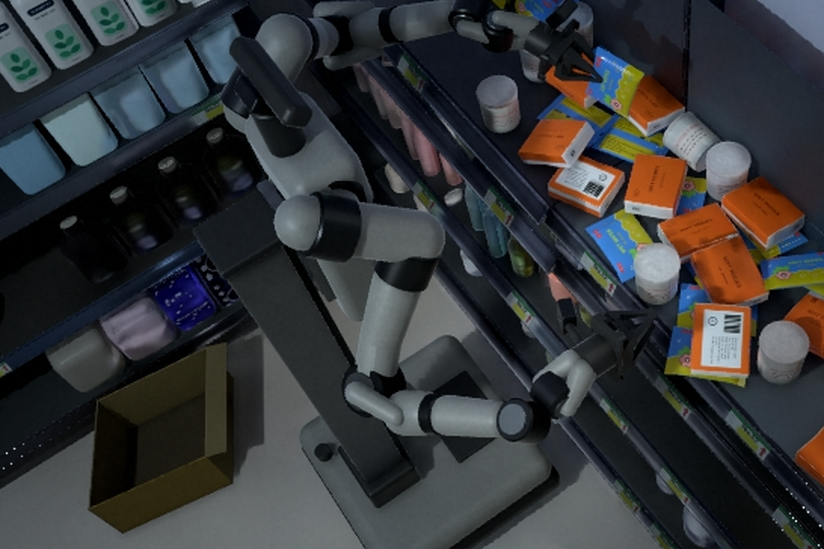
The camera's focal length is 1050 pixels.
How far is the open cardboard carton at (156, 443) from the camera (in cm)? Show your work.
Physical size ≈ 39.4 cm
Edges: (90, 474), (233, 409)
Apparent size = √((233 − 90)² + (474 − 409)²) = 157 px
Distance = focal length × physical size ÷ apparent size = 1050 × 39.4 ÷ 157 = 263.5 cm
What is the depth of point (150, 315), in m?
2.667
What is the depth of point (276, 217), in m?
1.473
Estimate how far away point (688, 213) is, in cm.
180.3
